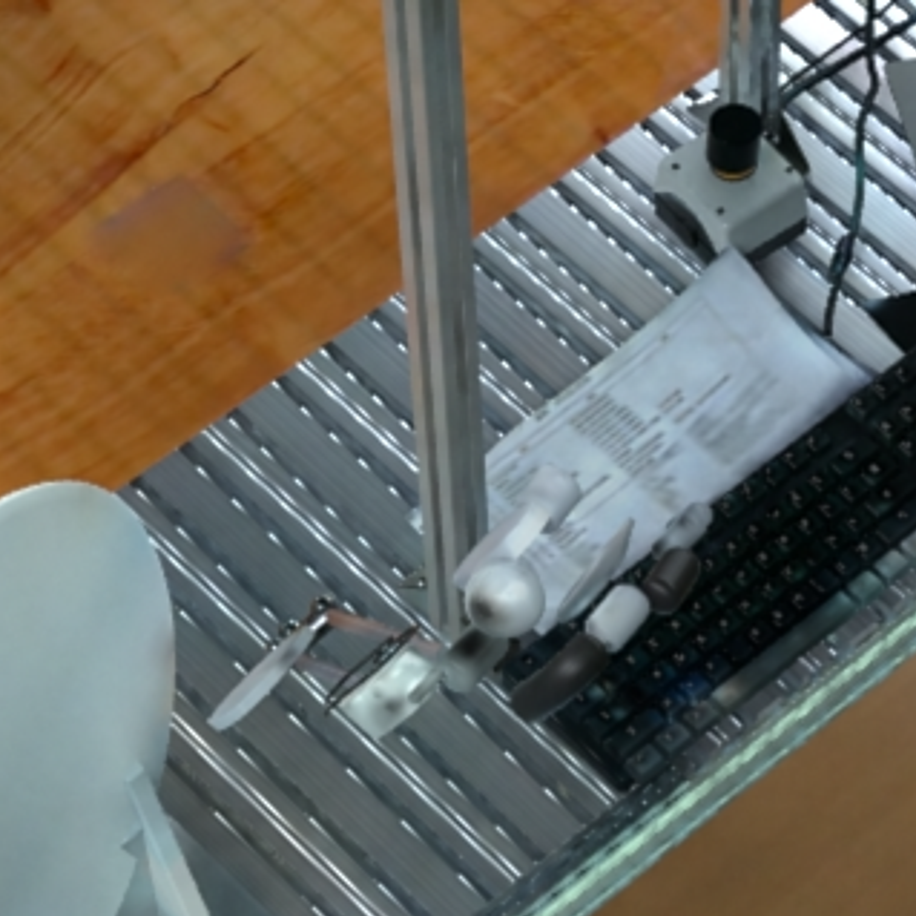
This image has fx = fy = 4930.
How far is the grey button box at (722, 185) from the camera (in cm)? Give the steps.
Real size ≈ 9.1 cm
Endpoints: (692, 139), (767, 255)
Size in the image = √((767 - 692)² + (255 - 139)²) = 138 px
Distance from the camera = focal length × real size / size in the image = 4930 × 9.1 / 138 = 325.1 cm
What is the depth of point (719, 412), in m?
3.19
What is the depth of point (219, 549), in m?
3.14
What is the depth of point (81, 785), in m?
2.81
